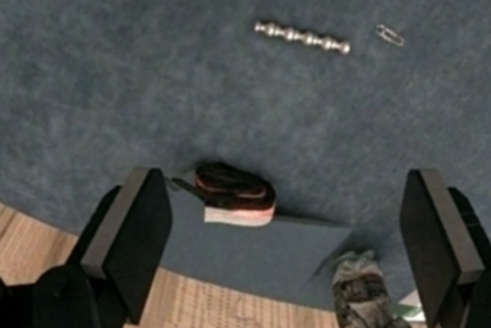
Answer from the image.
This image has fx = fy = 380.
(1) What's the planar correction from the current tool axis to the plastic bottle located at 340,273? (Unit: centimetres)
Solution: right 5.6 centimeters and down 31.5 centimeters
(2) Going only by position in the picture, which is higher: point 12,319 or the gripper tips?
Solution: the gripper tips
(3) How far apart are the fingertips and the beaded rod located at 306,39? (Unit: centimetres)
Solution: 22.2 centimeters
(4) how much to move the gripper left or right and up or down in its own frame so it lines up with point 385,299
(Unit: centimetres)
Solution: right 10.5 centimeters and down 31.0 centimeters
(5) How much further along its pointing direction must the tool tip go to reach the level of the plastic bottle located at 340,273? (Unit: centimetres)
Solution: 22.2 centimeters
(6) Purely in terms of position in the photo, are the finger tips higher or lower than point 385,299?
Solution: higher
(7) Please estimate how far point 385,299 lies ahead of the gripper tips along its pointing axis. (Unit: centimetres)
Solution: 17.5 centimeters
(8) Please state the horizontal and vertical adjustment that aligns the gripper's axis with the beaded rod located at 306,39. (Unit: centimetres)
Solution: right 1.0 centimeters and down 2.3 centimeters
